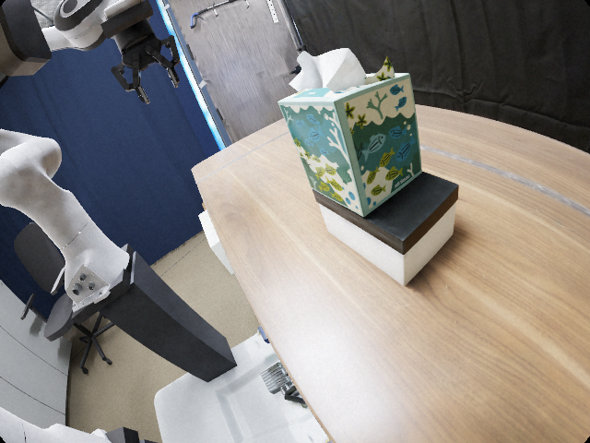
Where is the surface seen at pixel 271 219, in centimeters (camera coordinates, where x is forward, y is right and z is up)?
(47.5, -4.5, 0.4)

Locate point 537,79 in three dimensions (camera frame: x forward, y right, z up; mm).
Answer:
(313, 557, 324)

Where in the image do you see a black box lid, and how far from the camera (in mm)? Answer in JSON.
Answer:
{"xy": [415, 217], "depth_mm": 241}

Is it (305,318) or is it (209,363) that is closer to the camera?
(305,318)

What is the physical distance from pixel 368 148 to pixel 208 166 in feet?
2.505

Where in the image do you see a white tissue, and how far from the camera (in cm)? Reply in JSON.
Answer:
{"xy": [334, 65], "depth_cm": 21.4}

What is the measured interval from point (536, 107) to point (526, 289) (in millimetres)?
496

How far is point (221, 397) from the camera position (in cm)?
70.1

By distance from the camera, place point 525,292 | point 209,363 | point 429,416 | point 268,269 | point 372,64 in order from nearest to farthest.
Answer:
point 429,416 < point 525,292 < point 268,269 < point 209,363 < point 372,64

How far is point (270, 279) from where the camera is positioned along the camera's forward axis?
1.177 ft

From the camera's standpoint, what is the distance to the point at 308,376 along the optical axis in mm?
231

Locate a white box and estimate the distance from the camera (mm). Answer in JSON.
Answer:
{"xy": [421, 251], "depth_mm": 261}

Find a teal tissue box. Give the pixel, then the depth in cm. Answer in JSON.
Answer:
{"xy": [356, 136], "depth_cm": 22.0}

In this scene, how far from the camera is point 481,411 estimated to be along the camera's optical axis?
13.5 centimetres

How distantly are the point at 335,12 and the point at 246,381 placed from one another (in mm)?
1381

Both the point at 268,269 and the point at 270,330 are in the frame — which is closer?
the point at 270,330

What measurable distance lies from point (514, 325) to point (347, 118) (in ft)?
0.905

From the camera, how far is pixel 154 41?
0.334 m

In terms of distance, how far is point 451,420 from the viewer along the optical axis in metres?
0.143

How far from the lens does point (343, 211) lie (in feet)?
0.991

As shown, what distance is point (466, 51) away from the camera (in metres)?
0.442
